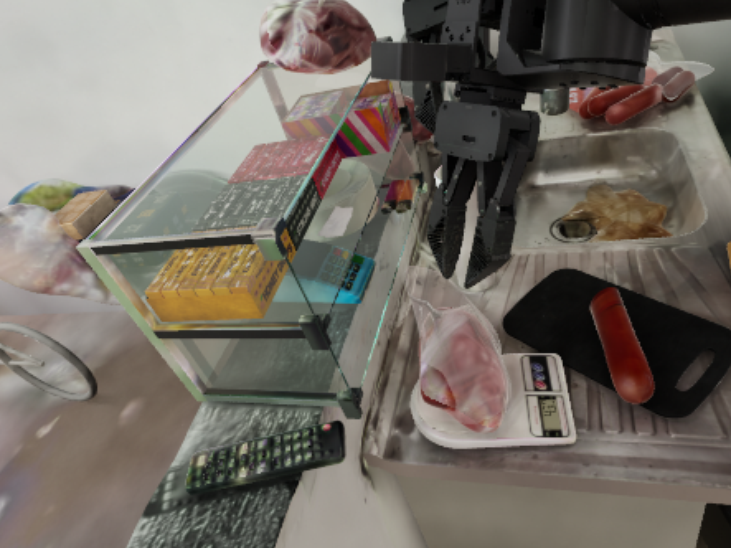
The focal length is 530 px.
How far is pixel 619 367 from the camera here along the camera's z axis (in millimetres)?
656

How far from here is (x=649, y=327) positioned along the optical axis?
28.95 inches

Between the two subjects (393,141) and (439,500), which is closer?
(393,141)

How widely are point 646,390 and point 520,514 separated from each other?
30.6 cm

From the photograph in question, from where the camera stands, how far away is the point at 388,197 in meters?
0.838

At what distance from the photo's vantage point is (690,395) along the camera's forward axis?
642mm

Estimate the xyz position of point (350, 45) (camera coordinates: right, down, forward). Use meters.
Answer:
(-0.018, -0.275, 0.643)

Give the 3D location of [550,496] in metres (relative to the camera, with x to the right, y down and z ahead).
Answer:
(0.264, 0.317, 0.755)

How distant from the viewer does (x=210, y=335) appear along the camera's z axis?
543 millimetres

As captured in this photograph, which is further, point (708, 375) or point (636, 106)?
point (636, 106)

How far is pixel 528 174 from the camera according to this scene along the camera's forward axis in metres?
1.258

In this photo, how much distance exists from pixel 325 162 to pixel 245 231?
28.8 cm

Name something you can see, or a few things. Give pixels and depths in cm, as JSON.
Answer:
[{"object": "steel sink basin", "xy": [660, 157], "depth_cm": 113.9}, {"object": "glass display case", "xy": [210, 306], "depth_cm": 51.4}, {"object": "red sausage log", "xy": [608, 312], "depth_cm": 72.2}, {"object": "black remote control", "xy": [276, 454], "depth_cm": 54.1}]

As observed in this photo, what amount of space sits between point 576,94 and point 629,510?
0.945 meters

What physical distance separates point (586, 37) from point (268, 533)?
0.488m

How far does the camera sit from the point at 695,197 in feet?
3.082

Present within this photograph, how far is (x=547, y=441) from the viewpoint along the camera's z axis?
0.638m

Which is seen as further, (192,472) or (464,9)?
(192,472)
